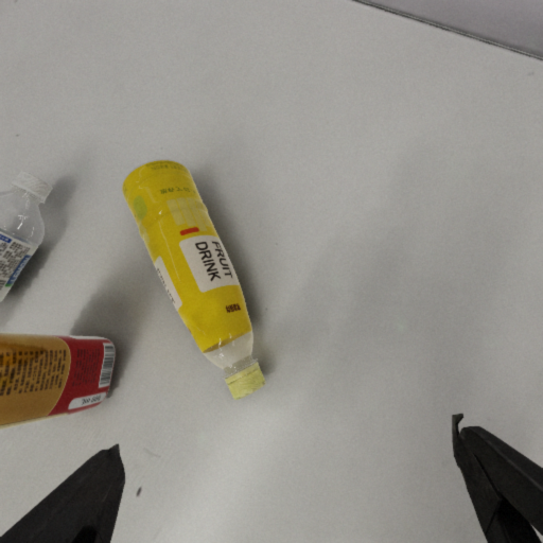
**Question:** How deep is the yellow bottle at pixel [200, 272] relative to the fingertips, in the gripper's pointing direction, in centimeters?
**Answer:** Looks like 16.2 cm.

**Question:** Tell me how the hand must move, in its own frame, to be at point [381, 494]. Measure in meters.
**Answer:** The hand-frame displacement from the fingertips to point [381, 494] is 0.085 m to the right, 0.172 m down and 0.088 m forward.

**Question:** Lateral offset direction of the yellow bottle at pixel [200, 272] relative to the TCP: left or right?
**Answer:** It's left for the yellow bottle at pixel [200, 272].

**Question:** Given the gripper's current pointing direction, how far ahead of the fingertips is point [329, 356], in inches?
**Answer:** I'd say 6.2 in.

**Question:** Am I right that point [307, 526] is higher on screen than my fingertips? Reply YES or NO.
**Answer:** NO.

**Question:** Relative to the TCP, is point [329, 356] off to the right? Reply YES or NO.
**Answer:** YES

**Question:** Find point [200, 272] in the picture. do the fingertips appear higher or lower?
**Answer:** In the picture, the fingertips appear lower than point [200, 272].

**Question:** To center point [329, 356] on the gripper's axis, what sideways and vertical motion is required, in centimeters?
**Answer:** Go 5.0 cm to the right and 9.0 cm down.

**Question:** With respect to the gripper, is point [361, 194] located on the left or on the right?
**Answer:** My answer: right.

